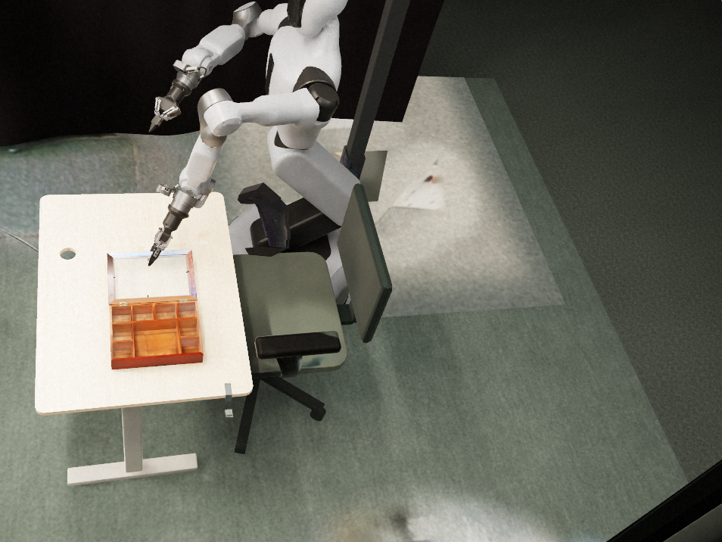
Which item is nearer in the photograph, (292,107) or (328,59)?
(292,107)

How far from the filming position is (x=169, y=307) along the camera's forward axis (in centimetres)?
236.3

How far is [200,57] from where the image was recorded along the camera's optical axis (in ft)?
8.426

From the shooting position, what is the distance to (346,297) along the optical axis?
3296 millimetres

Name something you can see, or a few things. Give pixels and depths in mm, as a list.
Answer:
- brown wooden compartment box (164, 316): 2371 mm

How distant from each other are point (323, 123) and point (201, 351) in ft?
2.537

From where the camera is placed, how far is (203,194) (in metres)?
2.405

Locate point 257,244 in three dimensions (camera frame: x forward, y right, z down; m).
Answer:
(3.048, -0.408, -0.103)

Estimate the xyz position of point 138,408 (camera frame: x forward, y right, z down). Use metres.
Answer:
(2.361, -0.681, 0.419)

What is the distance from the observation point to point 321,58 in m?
2.350

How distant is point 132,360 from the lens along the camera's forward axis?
7.258 feet

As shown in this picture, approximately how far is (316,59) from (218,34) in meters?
0.523

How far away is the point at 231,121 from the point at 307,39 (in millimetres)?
490

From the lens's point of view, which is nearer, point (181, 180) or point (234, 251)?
point (181, 180)

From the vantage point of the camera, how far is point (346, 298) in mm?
3340

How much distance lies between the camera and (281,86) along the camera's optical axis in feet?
7.780

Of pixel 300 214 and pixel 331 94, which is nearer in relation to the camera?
pixel 331 94

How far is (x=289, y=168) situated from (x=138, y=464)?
1154mm
